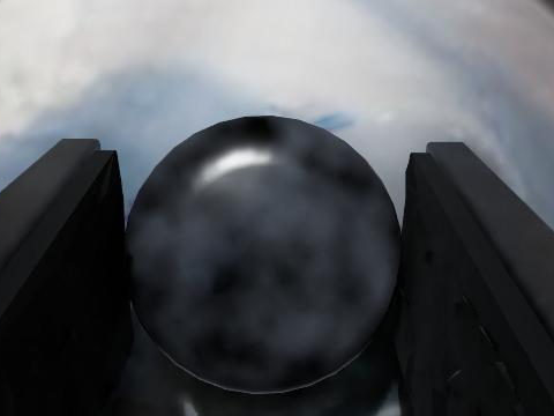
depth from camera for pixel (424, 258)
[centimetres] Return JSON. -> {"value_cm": 6.5}
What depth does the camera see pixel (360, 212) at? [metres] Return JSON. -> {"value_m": 0.071}
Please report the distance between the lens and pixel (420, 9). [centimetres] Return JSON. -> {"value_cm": 9.4}
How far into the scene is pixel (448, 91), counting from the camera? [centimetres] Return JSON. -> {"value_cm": 9.3}
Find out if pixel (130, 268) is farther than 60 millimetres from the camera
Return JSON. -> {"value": true}
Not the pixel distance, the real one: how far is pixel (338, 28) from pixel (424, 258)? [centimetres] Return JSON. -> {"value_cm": 4.1}
